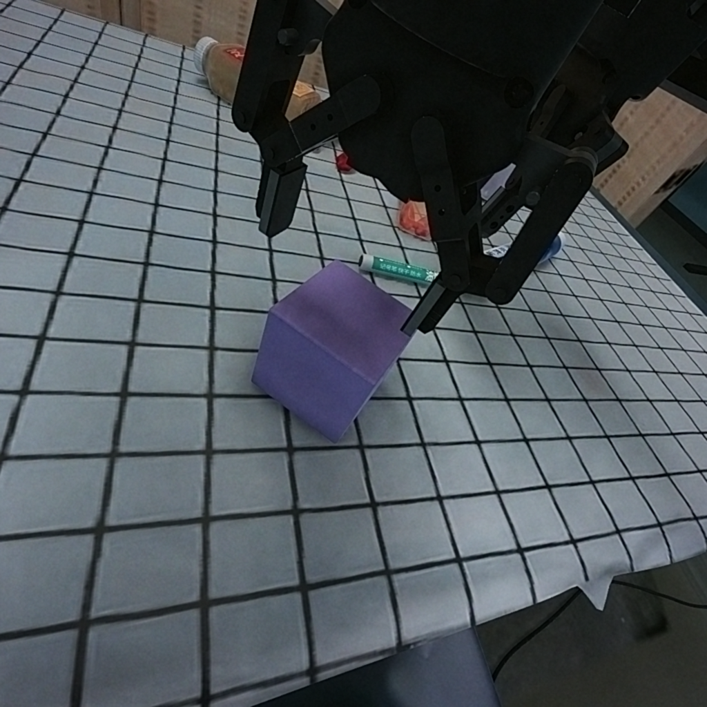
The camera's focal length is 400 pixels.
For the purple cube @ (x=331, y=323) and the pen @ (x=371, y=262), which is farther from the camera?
The pen

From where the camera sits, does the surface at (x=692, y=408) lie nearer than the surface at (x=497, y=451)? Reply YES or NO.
NO

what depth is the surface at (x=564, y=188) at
13.4 cm

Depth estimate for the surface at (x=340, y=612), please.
20.1 cm

